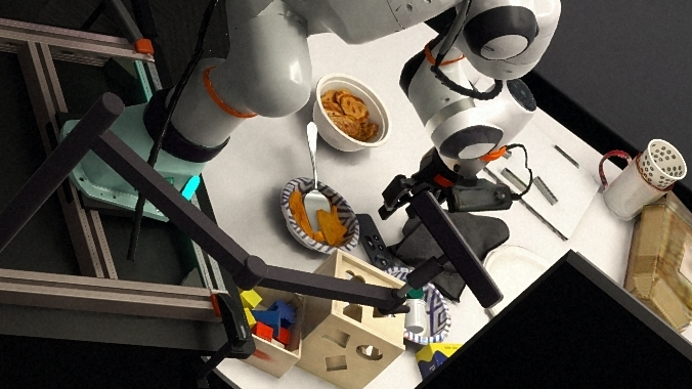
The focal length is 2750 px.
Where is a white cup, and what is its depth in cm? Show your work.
Location: (661, 171)
Endpoints: (646, 149), (677, 180)
Span in the image = sqrt((677 - 646)^2 + (180 - 149)^2) = 44 px
Actual span: about 7.9 cm
Distance = focal length * actual span / span in the image = 2750 * 7.9 / 44 = 493.8 cm
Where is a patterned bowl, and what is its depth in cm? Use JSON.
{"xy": [302, 185], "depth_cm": 452.2}
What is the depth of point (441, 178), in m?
4.41
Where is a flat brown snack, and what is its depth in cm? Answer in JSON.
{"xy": [361, 117], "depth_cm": 470.7}
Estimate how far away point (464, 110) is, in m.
4.26
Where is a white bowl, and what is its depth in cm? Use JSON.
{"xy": [381, 109], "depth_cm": 471.4}
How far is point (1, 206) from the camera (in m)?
4.00
